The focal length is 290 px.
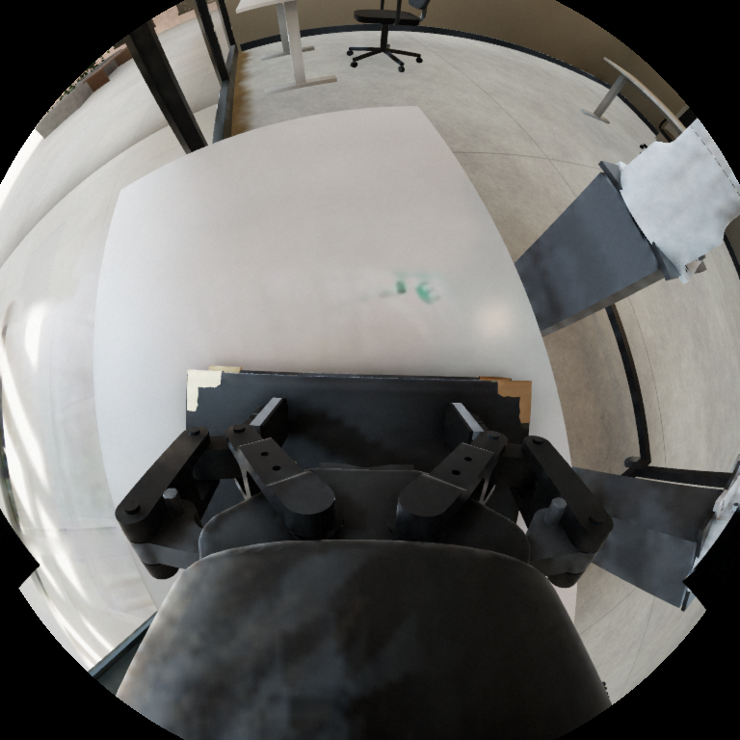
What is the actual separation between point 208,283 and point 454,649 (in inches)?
9.73

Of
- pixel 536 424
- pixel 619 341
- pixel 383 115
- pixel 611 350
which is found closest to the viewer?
pixel 536 424

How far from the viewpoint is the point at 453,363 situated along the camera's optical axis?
0.195m

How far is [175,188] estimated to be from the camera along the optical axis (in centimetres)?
21.5

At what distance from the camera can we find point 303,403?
15.3cm

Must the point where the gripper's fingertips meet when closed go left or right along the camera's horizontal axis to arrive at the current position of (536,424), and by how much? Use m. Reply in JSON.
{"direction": "right", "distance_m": 0.129}

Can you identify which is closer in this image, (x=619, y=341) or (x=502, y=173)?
(x=619, y=341)

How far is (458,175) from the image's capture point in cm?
22.5

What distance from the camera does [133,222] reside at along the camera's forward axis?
0.682 feet

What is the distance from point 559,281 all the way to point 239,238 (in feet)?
1.469

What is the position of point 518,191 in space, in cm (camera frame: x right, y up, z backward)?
(75.4, 90.5, -110.9)

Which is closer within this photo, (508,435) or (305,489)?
(305,489)

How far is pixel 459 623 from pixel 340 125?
0.366 metres

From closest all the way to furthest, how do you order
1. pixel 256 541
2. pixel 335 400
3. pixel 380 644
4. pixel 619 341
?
pixel 380 644, pixel 256 541, pixel 335 400, pixel 619 341

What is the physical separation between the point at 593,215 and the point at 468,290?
0.879 ft

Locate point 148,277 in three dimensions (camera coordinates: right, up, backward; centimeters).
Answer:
(-20.3, 8.5, -19.8)

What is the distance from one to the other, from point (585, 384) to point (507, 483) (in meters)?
1.212

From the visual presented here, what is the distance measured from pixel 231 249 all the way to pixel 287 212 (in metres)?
0.056

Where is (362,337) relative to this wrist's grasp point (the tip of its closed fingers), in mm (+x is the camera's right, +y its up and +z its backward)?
(-3, 46, -40)

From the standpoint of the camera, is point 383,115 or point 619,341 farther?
point 619,341

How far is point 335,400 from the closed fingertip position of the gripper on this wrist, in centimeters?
1.8

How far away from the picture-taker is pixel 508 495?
6.07 inches

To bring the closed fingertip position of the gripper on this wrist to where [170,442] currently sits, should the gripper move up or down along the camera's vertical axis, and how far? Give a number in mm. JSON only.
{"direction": "down", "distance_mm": 32}

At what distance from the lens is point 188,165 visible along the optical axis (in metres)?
0.221

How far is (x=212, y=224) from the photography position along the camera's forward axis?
20.7 centimetres

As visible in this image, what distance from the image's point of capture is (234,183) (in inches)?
8.49

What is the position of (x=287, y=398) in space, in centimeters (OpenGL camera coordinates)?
(-4.6, -1.6, -15.3)
